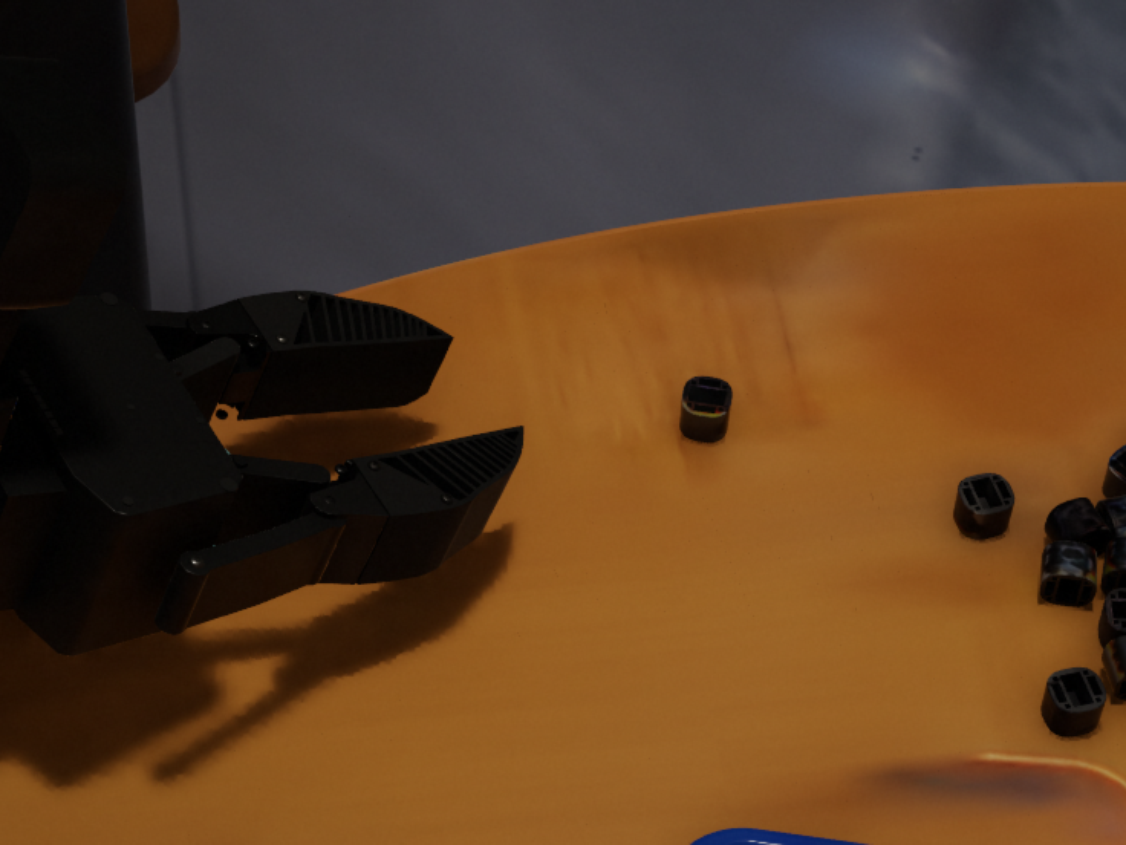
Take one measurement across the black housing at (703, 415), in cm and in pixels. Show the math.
Physical span ≈ 2.0 cm
Opposite edges: (700, 442), (710, 376)
Span in pixels = √((710 - 700)² + (442 - 376)²) = 67 px
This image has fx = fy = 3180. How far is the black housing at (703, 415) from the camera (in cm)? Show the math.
Depth = focal length × physical span / span in pixels = 3180 × 2.0 / 67 = 94.9 cm
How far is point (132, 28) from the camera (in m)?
1.497
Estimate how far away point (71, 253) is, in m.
0.747
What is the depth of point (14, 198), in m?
0.729
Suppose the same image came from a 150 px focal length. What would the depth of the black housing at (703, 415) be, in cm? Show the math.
Depth = focal length × physical span / span in pixels = 150 × 2.0 / 67 = 4.5 cm
